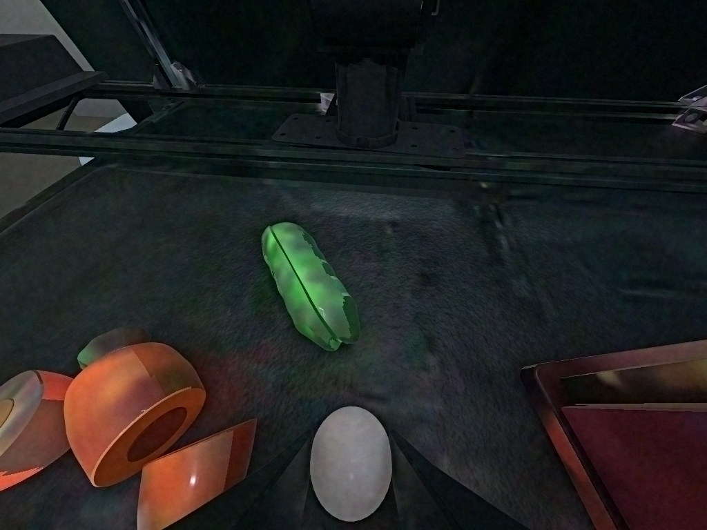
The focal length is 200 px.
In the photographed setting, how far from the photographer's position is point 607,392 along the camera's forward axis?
80 millimetres

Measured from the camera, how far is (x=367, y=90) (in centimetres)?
17.0

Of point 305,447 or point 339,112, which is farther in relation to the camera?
point 339,112

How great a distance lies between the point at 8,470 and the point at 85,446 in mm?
34

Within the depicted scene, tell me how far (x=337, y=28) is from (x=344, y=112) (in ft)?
0.189

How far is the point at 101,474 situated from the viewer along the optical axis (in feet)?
0.227

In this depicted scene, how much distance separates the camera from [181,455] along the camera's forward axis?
0.068m

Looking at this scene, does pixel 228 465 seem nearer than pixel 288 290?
Yes

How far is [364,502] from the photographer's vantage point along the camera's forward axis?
70 millimetres

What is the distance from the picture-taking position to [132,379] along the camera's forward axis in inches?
3.07

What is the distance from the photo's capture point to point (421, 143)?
8.24 inches

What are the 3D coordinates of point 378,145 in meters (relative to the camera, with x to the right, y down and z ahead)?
(0.025, -0.117, 0.202)

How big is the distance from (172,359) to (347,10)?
0.709ft

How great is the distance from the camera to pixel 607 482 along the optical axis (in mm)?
78

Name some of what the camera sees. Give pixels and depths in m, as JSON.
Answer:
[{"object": "red box", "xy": [577, 385], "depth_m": 0.091}, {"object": "orange carrot", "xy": [121, 408], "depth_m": 0.072}, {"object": "green cucumber", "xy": [334, 321], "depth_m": 0.097}, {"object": "white egg", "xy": [354, 444], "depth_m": 0.077}]

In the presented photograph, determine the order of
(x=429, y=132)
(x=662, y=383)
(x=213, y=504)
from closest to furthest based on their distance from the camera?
(x=213, y=504) → (x=662, y=383) → (x=429, y=132)

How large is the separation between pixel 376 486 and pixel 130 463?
0.093m

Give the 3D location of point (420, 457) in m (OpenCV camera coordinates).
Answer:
(0.021, 0.059, 0.063)
